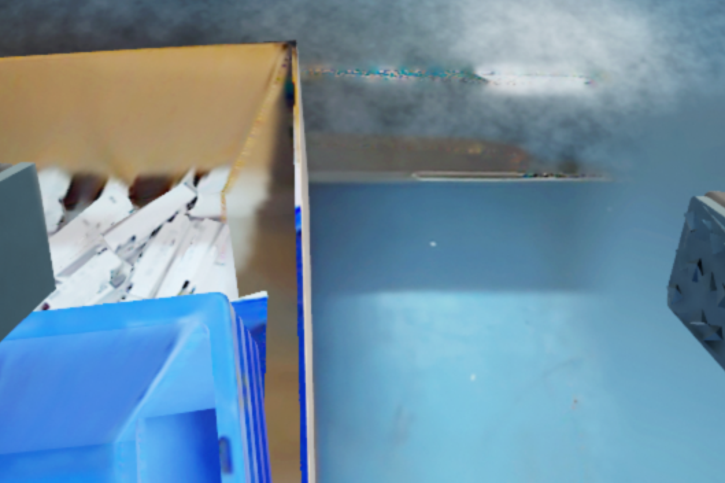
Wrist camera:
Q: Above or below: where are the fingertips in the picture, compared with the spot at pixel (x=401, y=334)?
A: above
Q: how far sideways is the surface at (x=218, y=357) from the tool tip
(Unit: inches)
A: left 3.4 inches
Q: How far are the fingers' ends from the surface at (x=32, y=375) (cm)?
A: roughly 37.7 centimeters
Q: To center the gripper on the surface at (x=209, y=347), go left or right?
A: left
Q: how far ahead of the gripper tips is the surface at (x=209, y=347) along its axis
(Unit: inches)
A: roughly 9.6 inches
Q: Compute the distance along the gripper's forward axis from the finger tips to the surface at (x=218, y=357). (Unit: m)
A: roughly 0.207 meters
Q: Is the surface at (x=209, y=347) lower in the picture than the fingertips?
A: yes
